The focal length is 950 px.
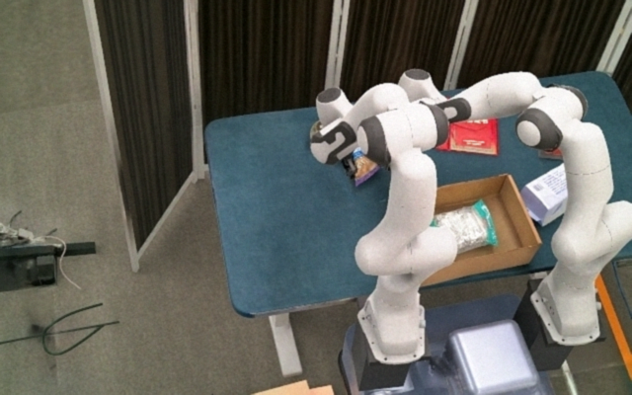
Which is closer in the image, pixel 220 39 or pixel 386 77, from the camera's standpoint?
pixel 220 39

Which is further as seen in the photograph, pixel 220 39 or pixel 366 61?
pixel 366 61

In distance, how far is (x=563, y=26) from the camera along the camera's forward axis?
3.358 m

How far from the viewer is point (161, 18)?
9.485 feet

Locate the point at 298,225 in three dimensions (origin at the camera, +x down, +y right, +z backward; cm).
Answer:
(8.4, -5.1, -280.7)

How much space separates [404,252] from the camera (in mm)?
2297

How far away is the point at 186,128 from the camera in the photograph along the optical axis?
136.35 inches

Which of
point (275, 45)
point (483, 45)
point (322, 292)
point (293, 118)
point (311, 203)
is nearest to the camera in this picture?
point (322, 292)

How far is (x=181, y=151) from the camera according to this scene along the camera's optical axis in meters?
3.507

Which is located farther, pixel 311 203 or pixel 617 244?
pixel 311 203

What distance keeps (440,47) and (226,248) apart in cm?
125.9

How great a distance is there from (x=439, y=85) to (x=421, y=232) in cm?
155.1

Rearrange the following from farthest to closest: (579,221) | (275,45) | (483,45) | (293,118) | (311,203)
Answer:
(483,45) > (275,45) > (293,118) > (311,203) > (579,221)

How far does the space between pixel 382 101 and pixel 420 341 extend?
2.380 feet

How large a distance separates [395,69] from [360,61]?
0.171 m

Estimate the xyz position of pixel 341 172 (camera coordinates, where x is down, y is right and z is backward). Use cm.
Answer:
(-7.8, 7.8, -292.8)

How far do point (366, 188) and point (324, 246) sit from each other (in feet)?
0.824

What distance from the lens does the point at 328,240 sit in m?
2.783

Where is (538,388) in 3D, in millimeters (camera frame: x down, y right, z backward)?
(526, 613, -2606)

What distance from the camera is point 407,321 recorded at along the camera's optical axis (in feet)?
8.253

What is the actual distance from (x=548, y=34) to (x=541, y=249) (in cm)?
96.6

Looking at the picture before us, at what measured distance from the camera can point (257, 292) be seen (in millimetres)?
2671

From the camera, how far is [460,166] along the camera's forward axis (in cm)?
296.5
